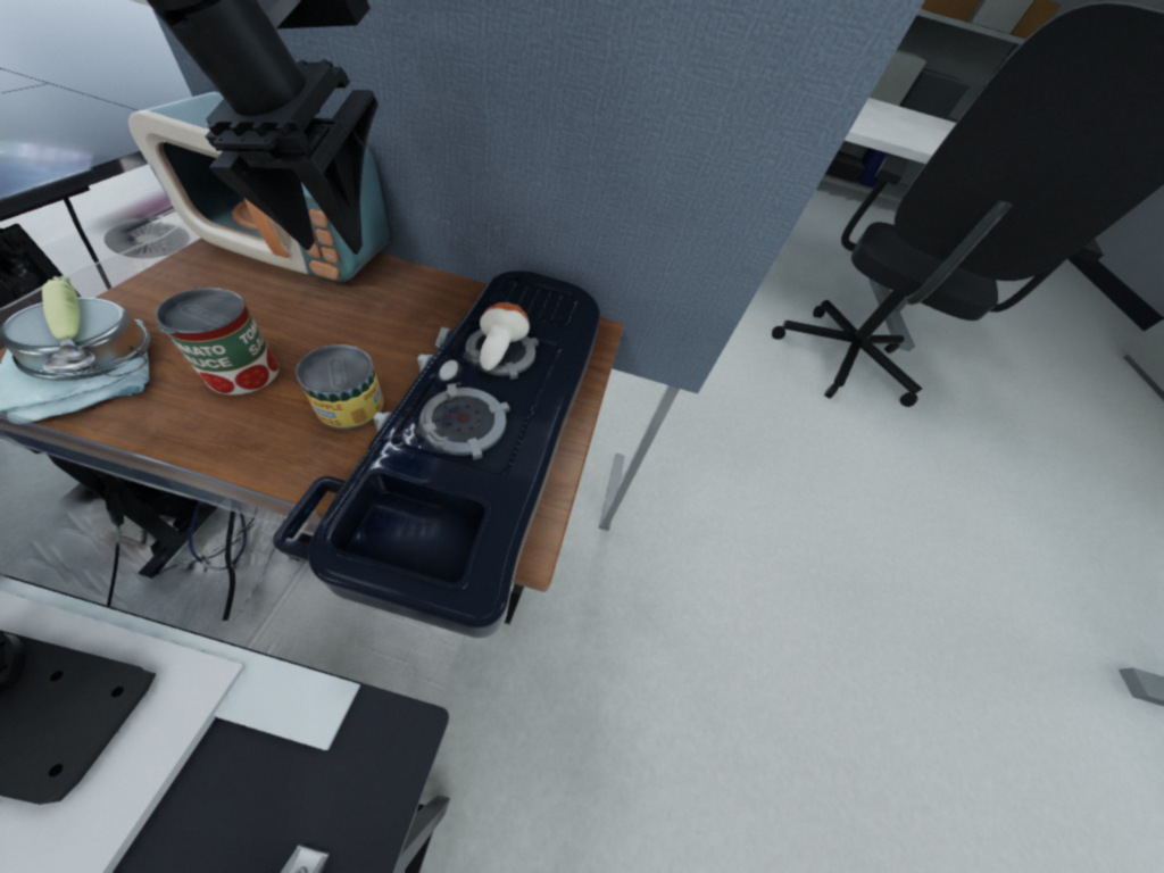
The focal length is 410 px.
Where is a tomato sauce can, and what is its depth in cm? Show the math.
Pixel: (202, 322)
Edge pixels: (191, 364), (249, 313)
Size in pixels = √((249 − 191)² + (364 − 313)²) = 77 px
Actual size ≈ 7.3 cm
Depth = focal length × actual size / size in pixels = 410 × 7.3 / 77 = 38.9 cm
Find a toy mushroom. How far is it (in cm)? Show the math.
Pixel: (495, 321)
Edge pixels: (481, 347), (520, 307)
Size in pixels = √((520 − 481)² + (347 − 307)²) = 56 px
Actual size ≈ 6.0 cm
Depth = focal length × actual size / size in pixels = 410 × 6.0 / 56 = 43.9 cm
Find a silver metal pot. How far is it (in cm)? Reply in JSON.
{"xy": [31, 331], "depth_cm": 37.9}
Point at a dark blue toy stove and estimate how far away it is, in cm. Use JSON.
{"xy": [406, 496], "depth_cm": 37.6}
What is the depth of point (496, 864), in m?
0.729
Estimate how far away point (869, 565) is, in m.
1.234
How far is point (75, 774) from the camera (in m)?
0.242
